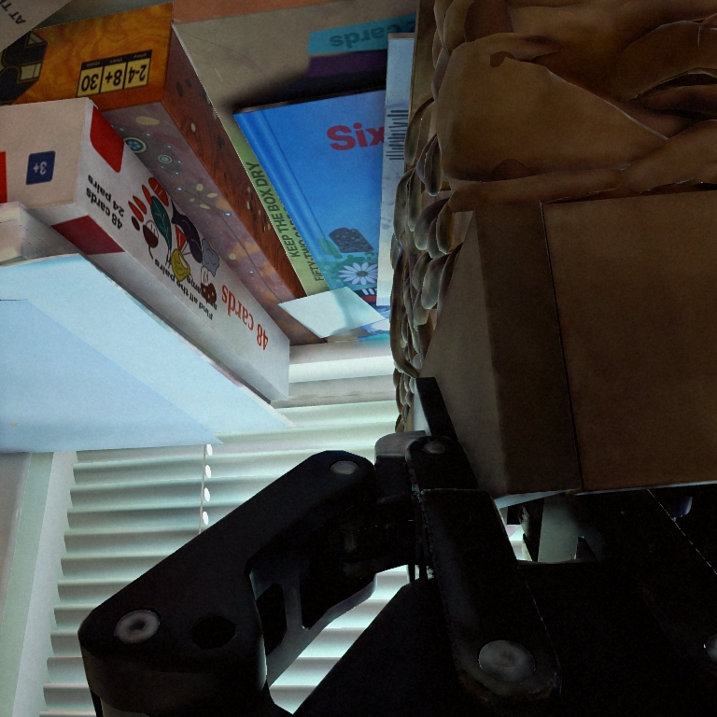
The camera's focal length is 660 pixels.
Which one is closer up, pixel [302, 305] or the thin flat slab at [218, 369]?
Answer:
thin flat slab at [218, 369]
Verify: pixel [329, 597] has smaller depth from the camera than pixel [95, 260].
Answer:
Yes.
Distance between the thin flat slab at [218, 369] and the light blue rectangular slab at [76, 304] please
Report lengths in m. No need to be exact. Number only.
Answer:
0.10
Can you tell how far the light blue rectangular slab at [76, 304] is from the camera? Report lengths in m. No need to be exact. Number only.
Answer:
0.29
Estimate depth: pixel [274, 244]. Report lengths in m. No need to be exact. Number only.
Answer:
0.40
